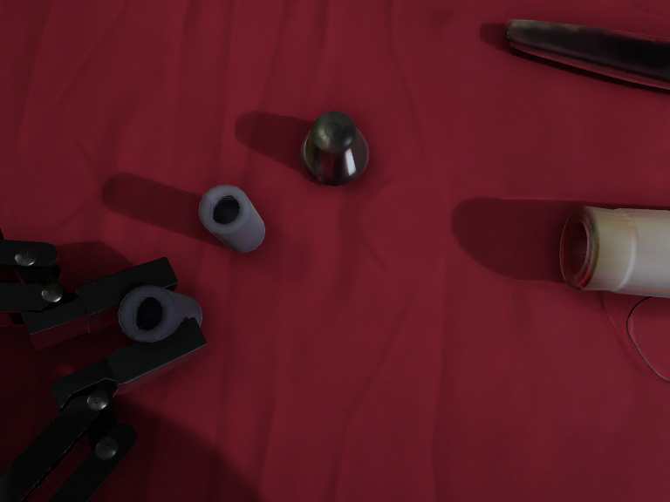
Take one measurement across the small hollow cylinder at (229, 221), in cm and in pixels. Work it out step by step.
Actual span ≈ 1.2 cm
Edges: (215, 236), (250, 201)
Span in pixels = √((250 − 215)² + (236 − 201)²) = 49 px
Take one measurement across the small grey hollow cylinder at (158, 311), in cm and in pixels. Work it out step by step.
Actual span ≈ 1.3 cm
Edges: (149, 285), (167, 337)
Span in pixels = √((167 − 149)² + (337 − 285)²) = 55 px
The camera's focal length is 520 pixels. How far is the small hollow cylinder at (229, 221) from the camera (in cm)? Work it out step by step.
Depth = focal length × actual span ÷ span in pixels = 520 × 1.2 ÷ 49 = 12.7 cm
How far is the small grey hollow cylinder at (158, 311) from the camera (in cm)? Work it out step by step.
Depth = focal length × actual span ÷ span in pixels = 520 × 1.3 ÷ 55 = 12.3 cm
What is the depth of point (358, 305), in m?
0.142
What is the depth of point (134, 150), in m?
0.151
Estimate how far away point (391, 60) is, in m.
0.155
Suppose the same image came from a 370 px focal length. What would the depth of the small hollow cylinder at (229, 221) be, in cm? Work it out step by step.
Depth = focal length × actual span ÷ span in pixels = 370 × 1.2 ÷ 49 = 9.1 cm
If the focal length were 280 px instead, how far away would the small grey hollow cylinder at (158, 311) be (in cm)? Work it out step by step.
Depth = focal length × actual span ÷ span in pixels = 280 × 1.3 ÷ 55 = 6.6 cm
